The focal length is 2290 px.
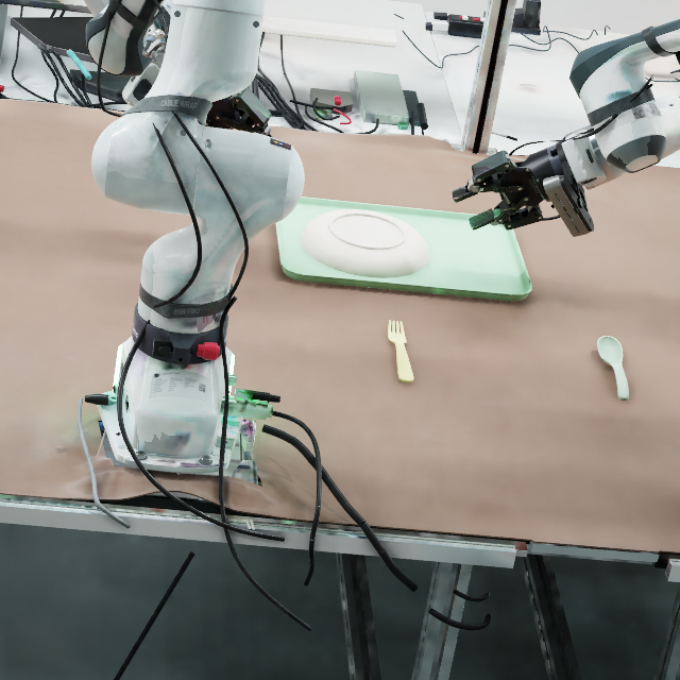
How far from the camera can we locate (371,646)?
355.2cm

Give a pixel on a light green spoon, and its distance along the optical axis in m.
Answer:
(613,351), 3.292 m

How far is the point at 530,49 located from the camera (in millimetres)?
4380

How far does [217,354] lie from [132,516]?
225 mm

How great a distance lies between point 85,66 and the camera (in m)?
3.99

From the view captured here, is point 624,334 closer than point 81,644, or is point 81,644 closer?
point 624,334

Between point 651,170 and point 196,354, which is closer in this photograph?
point 196,354

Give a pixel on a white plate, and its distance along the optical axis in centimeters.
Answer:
(358, 243), 342.6 centimeters

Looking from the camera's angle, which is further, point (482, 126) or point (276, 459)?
point (482, 126)

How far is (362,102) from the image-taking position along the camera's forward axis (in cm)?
398.0

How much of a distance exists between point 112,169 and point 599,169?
0.88m

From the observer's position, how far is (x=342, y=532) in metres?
2.80

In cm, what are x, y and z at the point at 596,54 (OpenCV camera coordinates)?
(36.1, -40.2, 322.4)

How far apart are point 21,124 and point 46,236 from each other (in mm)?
398

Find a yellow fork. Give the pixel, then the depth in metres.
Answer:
(403, 371), 3.146 metres

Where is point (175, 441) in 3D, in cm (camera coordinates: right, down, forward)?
(-20.0, 12.4, 279.2)

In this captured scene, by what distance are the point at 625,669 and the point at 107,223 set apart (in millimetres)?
1213

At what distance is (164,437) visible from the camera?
2.79 meters

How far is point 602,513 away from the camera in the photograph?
2.91m

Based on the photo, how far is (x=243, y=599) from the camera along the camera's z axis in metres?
3.92
